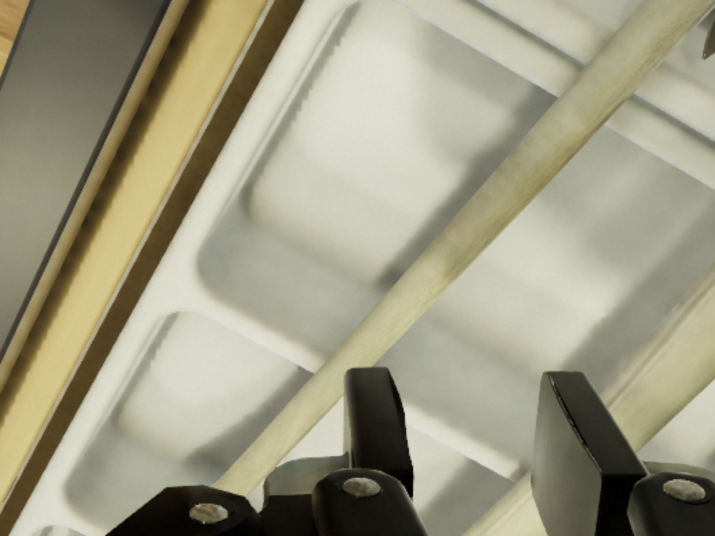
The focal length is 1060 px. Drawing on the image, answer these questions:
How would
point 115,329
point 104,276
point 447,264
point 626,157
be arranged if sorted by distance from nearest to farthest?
point 104,276 → point 447,264 → point 626,157 → point 115,329

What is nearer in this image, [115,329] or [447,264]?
[447,264]

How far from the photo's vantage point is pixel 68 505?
30.2 cm

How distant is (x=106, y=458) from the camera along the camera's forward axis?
323 mm

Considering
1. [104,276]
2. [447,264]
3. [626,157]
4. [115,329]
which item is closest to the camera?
[104,276]

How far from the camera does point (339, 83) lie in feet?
0.900

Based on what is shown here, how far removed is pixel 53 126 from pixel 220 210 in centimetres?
8.4

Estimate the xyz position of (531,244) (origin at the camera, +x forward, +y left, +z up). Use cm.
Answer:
(29.2, -4.6, 0.6)

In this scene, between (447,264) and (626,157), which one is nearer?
(447,264)

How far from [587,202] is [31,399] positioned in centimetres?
15.0

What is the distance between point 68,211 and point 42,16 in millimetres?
33

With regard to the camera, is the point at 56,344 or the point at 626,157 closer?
the point at 56,344

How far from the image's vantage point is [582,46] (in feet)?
0.724

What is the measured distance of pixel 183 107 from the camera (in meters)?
0.190

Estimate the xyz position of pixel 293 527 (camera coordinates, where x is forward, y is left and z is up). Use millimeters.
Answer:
(127, 8, -31)

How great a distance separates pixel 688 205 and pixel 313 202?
96 millimetres

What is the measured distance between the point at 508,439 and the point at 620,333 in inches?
1.89

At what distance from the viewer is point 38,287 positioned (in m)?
0.186

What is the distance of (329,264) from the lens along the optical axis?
0.295 metres

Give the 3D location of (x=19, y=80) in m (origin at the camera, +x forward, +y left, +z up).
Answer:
(0.162, 0.053, 0.029)

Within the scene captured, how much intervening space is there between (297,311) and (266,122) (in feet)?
0.189

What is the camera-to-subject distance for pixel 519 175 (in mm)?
225

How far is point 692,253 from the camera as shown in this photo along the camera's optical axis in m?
0.289
